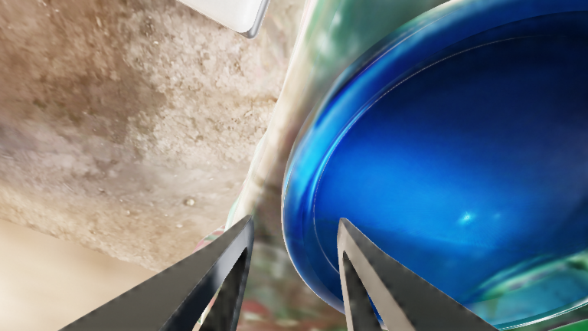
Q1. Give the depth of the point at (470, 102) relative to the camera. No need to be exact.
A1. 4 in

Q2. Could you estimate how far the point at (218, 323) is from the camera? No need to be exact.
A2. 3 in

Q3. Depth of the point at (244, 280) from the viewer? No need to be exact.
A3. 4 in

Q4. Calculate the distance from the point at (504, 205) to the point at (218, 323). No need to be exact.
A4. 5 in

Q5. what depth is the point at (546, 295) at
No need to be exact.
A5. 5 in

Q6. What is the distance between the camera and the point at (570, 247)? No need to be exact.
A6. 5 in

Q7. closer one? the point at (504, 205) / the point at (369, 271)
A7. the point at (369, 271)

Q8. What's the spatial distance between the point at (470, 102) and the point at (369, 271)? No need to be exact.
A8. 3 in

